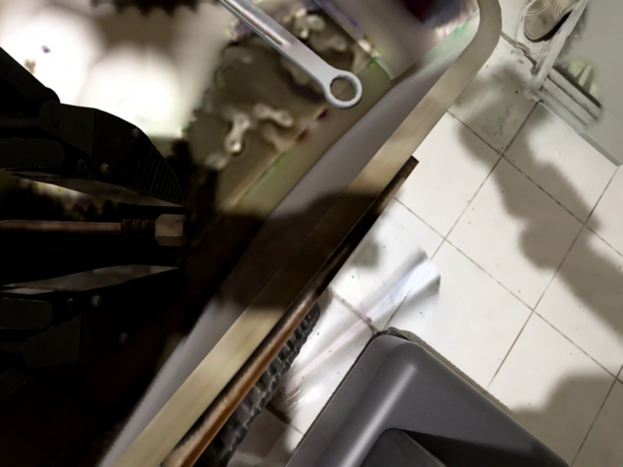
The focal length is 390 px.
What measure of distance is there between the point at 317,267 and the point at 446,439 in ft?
2.340

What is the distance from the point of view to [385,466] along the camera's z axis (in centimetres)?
61.3

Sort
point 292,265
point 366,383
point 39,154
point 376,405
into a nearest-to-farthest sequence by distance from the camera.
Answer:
point 39,154 < point 292,265 < point 376,405 < point 366,383

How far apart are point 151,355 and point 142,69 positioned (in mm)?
152

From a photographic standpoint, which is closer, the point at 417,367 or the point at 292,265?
the point at 292,265

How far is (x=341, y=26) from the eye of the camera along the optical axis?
0.773 ft

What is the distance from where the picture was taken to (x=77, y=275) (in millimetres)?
147

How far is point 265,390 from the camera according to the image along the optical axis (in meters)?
0.359

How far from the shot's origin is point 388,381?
71.8 centimetres

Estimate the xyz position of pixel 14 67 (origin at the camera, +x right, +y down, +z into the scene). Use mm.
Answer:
(-72, -40, 95)

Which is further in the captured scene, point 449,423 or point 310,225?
point 449,423

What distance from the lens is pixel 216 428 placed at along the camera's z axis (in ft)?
0.648

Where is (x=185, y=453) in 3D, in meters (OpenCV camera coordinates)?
(-0.063, 0.109, 0.194)

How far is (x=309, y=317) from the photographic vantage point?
487mm

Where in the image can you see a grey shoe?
(535, 33)

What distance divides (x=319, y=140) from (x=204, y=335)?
126 mm

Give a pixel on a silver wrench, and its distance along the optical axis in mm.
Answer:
(319, 74), 225 mm

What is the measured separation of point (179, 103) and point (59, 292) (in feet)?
0.430

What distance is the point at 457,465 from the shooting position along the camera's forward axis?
70.4cm
